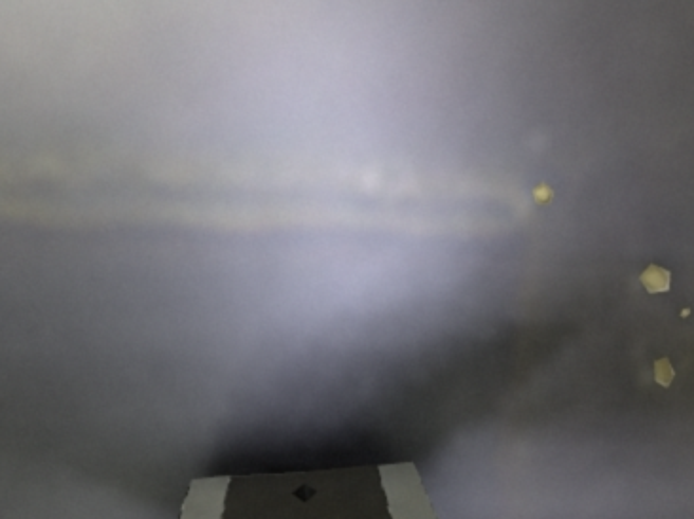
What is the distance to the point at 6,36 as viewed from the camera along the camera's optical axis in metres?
0.065

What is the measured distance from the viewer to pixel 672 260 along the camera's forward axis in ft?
0.270

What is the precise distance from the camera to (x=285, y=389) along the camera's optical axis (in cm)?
8.3

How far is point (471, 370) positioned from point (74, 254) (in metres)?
0.052

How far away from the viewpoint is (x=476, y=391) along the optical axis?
0.086m

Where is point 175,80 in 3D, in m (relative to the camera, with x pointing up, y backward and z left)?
(0.020, -0.069, 0.019)

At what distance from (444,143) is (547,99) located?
0.013 meters

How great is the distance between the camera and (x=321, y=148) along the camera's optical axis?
7.3cm

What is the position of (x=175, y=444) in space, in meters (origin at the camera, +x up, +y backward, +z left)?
(-0.024, -0.084, 0.023)

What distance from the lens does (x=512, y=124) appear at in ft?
0.243

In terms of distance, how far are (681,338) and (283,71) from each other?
63 millimetres

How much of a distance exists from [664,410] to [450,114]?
0.052 metres

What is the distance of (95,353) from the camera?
0.259 ft

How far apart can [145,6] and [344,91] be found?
0.023 m

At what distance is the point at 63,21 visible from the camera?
2.58 inches

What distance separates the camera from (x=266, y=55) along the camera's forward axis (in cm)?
6.9

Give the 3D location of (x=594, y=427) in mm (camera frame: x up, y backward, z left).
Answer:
(-23, -90, -34)
